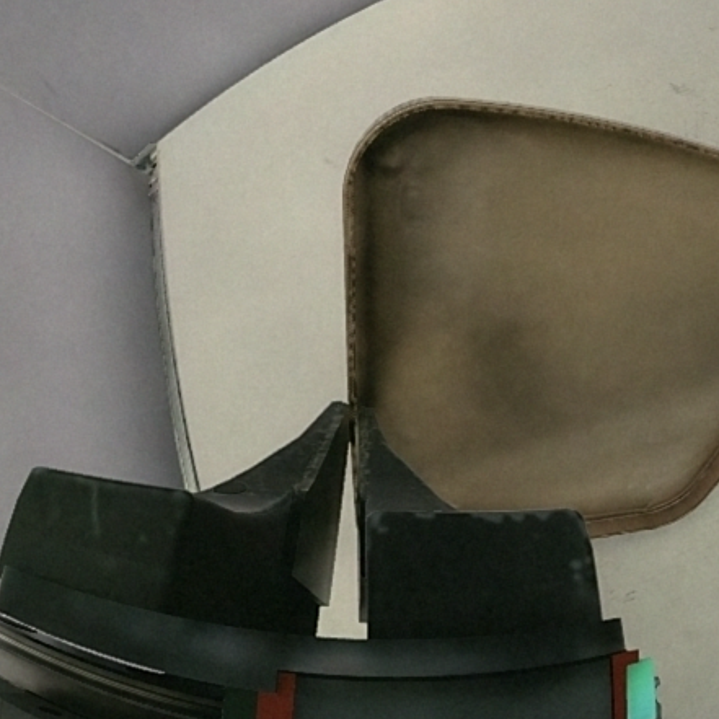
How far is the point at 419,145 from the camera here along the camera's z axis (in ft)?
0.317

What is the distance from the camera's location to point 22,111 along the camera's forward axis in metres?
0.323

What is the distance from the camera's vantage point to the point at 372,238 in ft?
0.371

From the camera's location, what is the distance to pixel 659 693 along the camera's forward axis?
6.87 inches

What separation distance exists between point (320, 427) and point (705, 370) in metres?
0.148

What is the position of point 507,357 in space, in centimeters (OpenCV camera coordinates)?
(4.8, 0.0, 13.7)

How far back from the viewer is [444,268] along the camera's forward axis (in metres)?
0.118

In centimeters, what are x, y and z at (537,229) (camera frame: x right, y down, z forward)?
(4.8, -3.5, 10.8)

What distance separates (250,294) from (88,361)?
0.164 metres

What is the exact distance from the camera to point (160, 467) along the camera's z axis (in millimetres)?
379

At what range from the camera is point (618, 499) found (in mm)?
189

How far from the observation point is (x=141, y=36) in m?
0.325

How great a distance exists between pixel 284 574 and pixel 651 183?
0.422ft

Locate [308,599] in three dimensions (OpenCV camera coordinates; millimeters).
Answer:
(-12, 58, 95)

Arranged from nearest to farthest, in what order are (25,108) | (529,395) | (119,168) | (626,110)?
(529,395)
(626,110)
(25,108)
(119,168)

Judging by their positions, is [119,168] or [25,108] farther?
[119,168]

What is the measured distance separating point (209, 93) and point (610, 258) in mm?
494

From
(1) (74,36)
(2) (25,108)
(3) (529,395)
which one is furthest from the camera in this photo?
(2) (25,108)

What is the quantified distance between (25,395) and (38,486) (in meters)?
0.327

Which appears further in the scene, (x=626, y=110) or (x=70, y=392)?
(x=70, y=392)

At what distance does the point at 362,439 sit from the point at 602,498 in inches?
5.90

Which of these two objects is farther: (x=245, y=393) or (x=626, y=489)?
(x=245, y=393)

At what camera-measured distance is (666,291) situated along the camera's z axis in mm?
116
